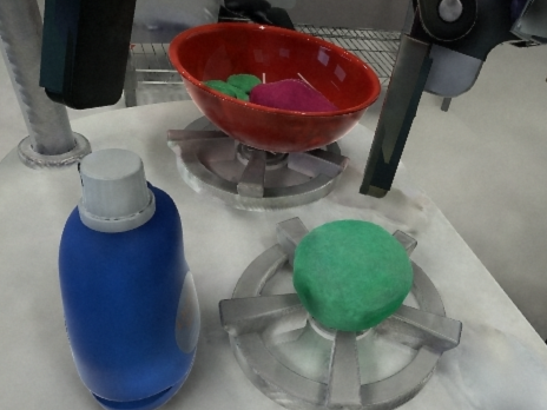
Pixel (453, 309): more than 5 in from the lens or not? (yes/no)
Yes

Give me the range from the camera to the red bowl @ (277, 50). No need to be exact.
18 in

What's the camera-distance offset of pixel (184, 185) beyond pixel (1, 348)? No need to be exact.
4 in

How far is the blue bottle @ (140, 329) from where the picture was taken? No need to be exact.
8 in

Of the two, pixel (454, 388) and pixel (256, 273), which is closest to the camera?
Pixel (454, 388)

